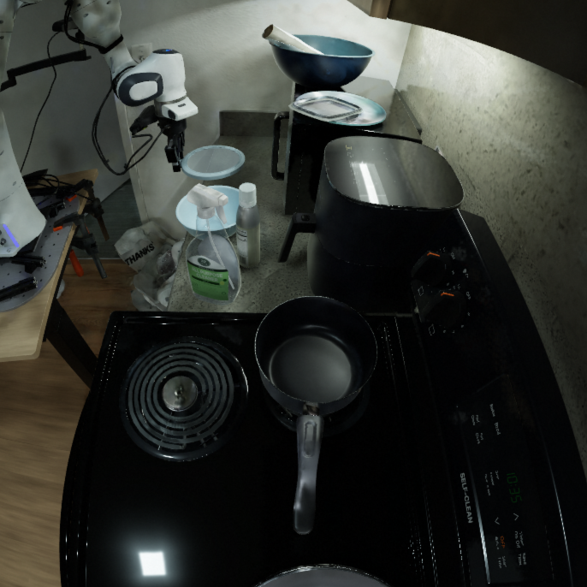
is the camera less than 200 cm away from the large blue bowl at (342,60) Yes.
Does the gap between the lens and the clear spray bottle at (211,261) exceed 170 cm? No.
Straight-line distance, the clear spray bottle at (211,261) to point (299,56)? 57.6 cm.
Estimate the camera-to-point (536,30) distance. 28.3 cm.
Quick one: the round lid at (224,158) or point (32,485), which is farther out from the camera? Point (32,485).
